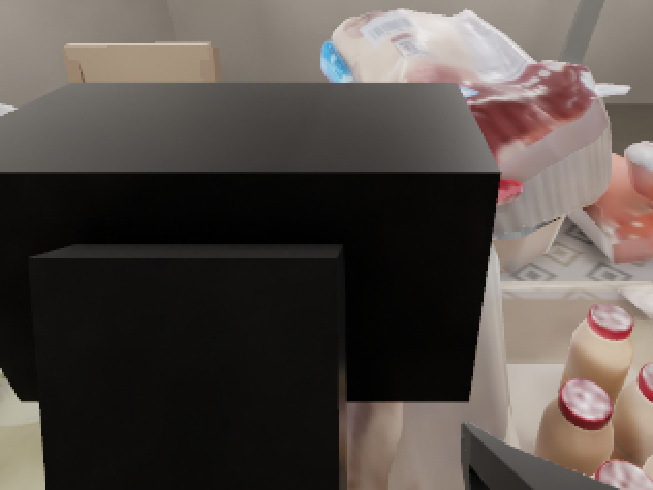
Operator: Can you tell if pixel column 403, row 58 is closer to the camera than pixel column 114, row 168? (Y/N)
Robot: N
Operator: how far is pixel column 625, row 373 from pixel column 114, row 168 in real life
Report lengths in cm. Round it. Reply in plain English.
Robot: The segment joining pixel column 114, row 168 and pixel column 625, row 373 has a length of 33 centimeters.
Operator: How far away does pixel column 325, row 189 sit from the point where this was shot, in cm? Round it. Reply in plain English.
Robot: The range from the camera to pixel column 325, row 189 is 3 centimeters.
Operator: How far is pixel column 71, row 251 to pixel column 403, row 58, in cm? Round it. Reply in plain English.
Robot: The distance of pixel column 71, row 251 from pixel column 403, row 58 is about 35 centimeters.
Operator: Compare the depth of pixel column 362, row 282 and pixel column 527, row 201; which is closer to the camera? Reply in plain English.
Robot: Of pixel column 362, row 282 and pixel column 527, row 201, the camera is closer to pixel column 362, row 282.
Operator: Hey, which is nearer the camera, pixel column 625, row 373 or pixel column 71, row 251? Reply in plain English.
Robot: Of pixel column 625, row 373 and pixel column 71, row 251, the camera is closer to pixel column 71, row 251.
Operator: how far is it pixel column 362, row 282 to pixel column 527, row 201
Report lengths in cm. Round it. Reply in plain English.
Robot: The straight-line distance between pixel column 362, row 282 and pixel column 527, row 201 is 37 centimeters.
